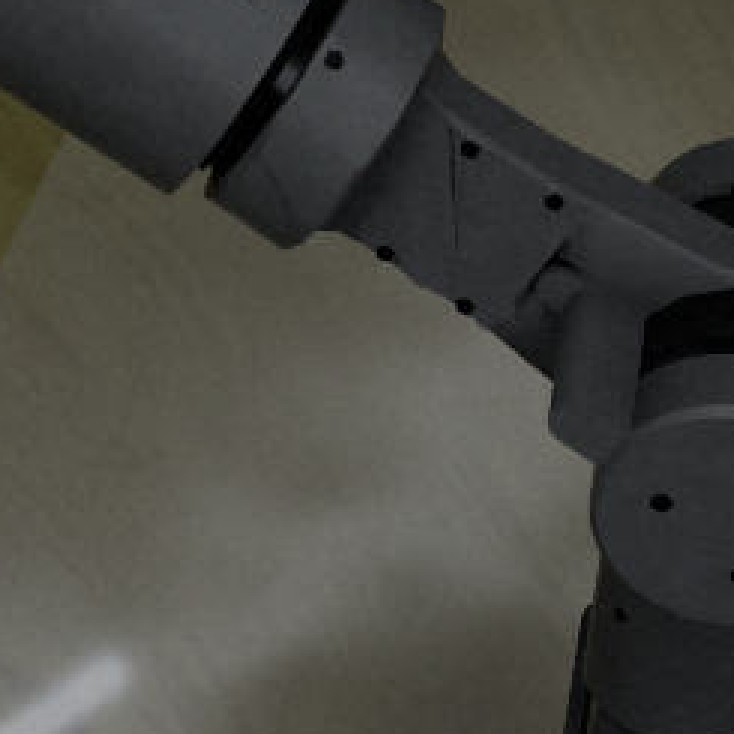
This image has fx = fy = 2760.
Please tell me the depth of pixel (x=504, y=262) as seen from the camera. I need it in inches. Tell me briefly.
Answer: That's 19.0 inches.
So how far is pixel (x=420, y=97) from pixel (x=618, y=702)? I need it in inches. Tell me briefly.
Answer: Estimated: 6.5 inches.
Along the viewing direction, how far away is pixel (x=666, y=280)? I need it in inches. Tell me briefly.
Answer: Roughly 19.0 inches from the viewpoint.
Is pixel (x=420, y=97) located more distant from the camera compared to pixel (x=618, y=702)?
Answer: nope
What's the range from the camera to pixel (x=223, y=136)? I need it in inches. Tell me briefly.
Answer: Around 18.3 inches.
closest to cam between pixel (x=561, y=426) and pixel (x=675, y=711)? Tell me briefly.
Answer: It looks like pixel (x=561, y=426) is nearer.
Taking depth into account, what's the distance between pixel (x=561, y=426) and pixel (x=223, y=136)? I need it in inches. Tell me briefly.
Answer: About 2.9 inches.
